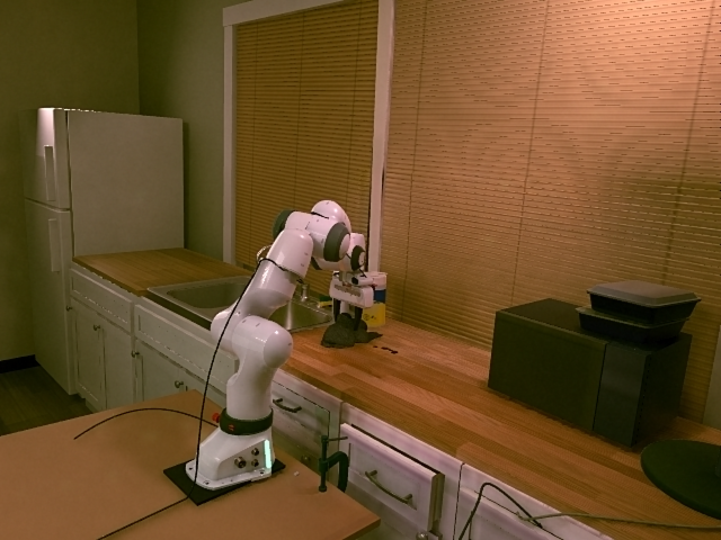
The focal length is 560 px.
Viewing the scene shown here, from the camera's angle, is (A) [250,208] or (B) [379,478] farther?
(A) [250,208]

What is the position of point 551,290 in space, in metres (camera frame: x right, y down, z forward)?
(0.619, 0.068, 1.819)

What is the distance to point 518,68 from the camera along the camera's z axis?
1818mm

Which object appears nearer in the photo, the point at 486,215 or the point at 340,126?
the point at 486,215

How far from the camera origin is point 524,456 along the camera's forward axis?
1303 millimetres

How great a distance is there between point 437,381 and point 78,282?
7.345 feet

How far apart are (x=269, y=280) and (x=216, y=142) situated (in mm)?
2193

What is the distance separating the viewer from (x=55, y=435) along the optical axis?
1511 millimetres

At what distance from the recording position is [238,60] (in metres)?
2.954

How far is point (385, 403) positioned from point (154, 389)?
136.2cm

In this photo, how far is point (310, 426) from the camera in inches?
67.32

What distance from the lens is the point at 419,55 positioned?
2.101 metres

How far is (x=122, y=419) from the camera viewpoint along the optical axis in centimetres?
163.2

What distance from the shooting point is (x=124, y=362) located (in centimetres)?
269.3

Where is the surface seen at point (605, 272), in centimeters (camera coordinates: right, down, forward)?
(73.7, 0.8, 168.6)

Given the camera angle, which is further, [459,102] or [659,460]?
[459,102]

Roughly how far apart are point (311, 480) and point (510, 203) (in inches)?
43.25
